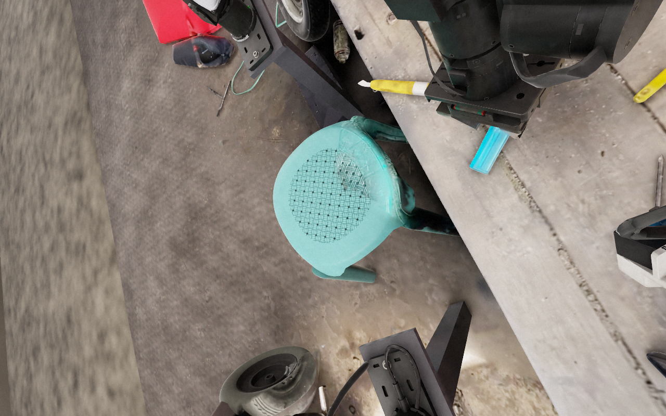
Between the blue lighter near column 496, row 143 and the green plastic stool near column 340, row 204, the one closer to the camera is the blue lighter.
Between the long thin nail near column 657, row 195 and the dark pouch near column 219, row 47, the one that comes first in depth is the long thin nail.
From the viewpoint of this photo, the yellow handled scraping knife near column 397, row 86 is 43.1 centimetres away.
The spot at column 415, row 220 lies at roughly 61.4 centimetres from the camera.
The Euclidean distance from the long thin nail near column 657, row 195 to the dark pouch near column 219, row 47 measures 179.9 centimetres.
